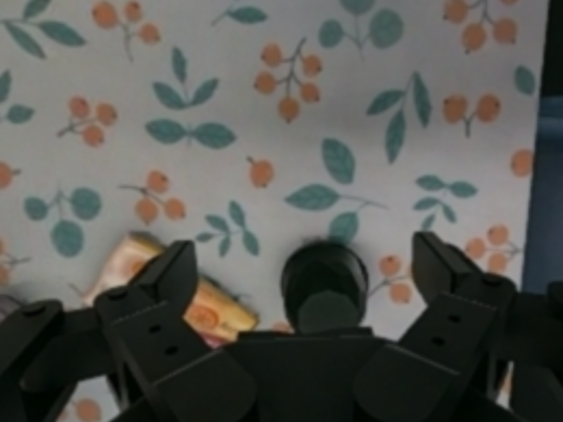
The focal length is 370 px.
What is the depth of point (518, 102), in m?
0.327
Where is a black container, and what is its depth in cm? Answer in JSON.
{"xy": [319, 286], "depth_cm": 29.0}
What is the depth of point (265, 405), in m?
0.063
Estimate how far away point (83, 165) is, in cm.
33.9
